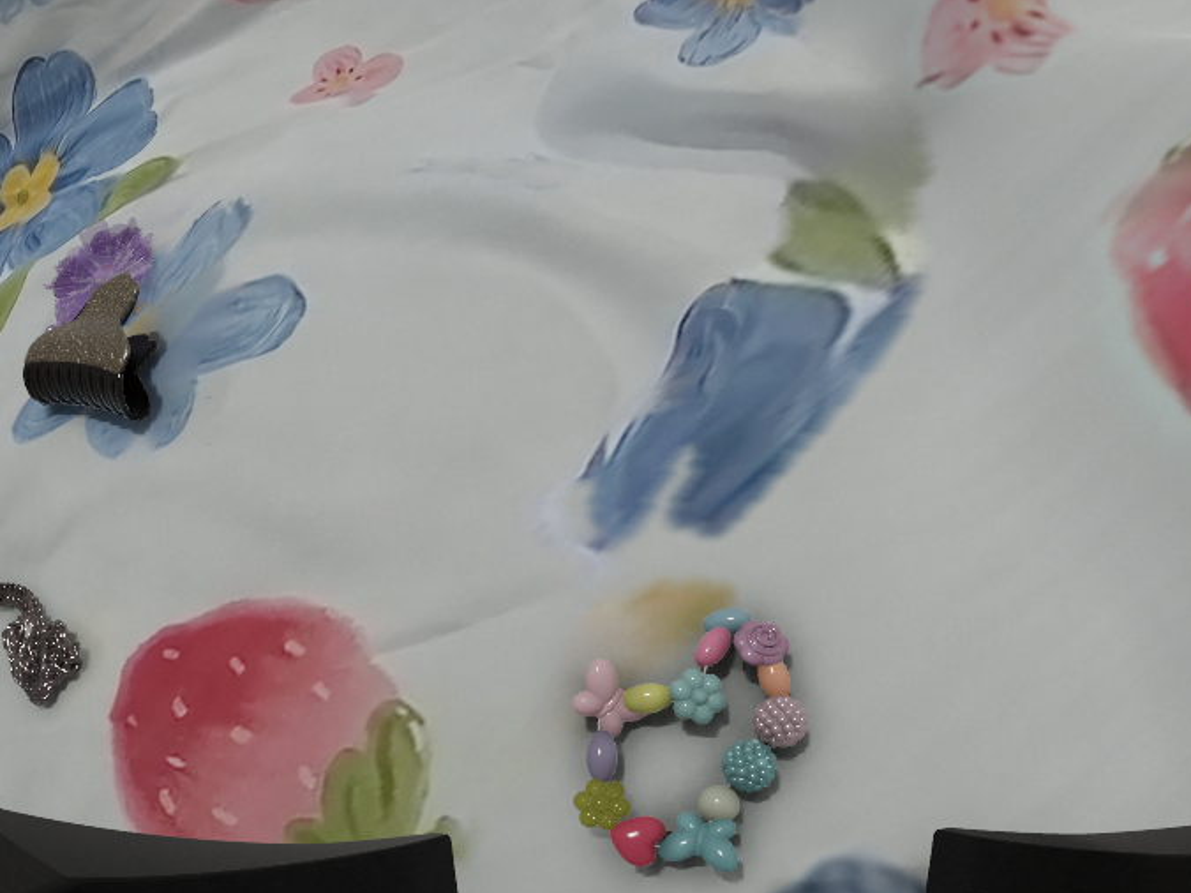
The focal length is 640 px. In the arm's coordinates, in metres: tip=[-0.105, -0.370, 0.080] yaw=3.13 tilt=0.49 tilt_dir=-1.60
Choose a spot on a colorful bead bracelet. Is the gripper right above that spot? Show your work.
Colorful bead bracelet: at (787, 727)
Spot straight below the gripper: (687, 865)
Error right in the image ≈ 0.024 m
Error up in the image ≈ 0.033 m
Image right, in the arm's axes = (cos(yaw), sin(yaw)) = (cos(3.13), sin(3.13)) = (-1.000, 0.012)
Image up, in the arm's axes = (-sin(yaw), cos(yaw)) = (-0.012, -1.000)
Move = error right · image right + error up · image up = 0.024 · (-1.000, 0.012) + 0.033 · (-0.012, -1.000) = (-0.024, -0.033) m
Goal = tip + move = (-0.105, -0.370) + (-0.024, -0.033) = (-0.129, -0.403) m
Distance to move = √((-0.024)² + (-0.033)²) = 0.041 m
Lined up (within 0.02 m)? 0.041 ≥ 0.02, so no
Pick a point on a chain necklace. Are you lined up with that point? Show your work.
Chain necklace: at (44, 683)
Spot straight below the gripper: (687, 865)
Error right in the image ≈ -0.222 m
Error up in the image ≈ 0.015 m
Image right, in the arm's axes = (cos(yaw), sin(yaw)) = (cos(3.13), sin(3.13)) = (-1.000, 0.012)
Image up, in the arm's axes = (-sin(yaw), cos(yaw)) = (-0.012, -1.000)
Move = error right · image right + error up · image up = -0.222 · (-1.000, 0.012) + 0.015 · (-0.012, -1.000) = (0.222, -0.018) m
Goal = tip + move = (-0.105, -0.370) + (0.222, -0.018) = (0.117, -0.388) m
Distance to move = √(0.222² + (-0.018)²) = 0.223 m
Lined up (within 0.02 m)? 0.223 ≥ 0.02, so no
